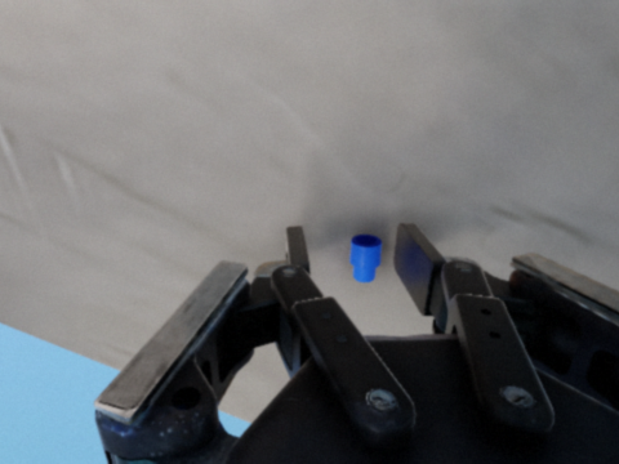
Check whether the distance from the camera to the spot at pixel (419,436) is below 9.8 cm. Answer yes or no.
yes
What's the distance from my viewpoint to the spot at pixel (206,458)?
roughly 7.5 cm
Tell me how far it is between the spot at pixel (312,460) and the spot at pixel (602,357).
roughly 8.8 cm
Estimate how far the spot at pixel (304,356) lies from the spot at pixel (206,458) in the physical scene.
roughly 3.6 cm
Tell me the distance from the camera to the spot at pixel (304,356).
roughly 10.5 cm
The spot at pixel (419,436) to the spot at pixel (476,406), how far?
roughly 1.4 cm
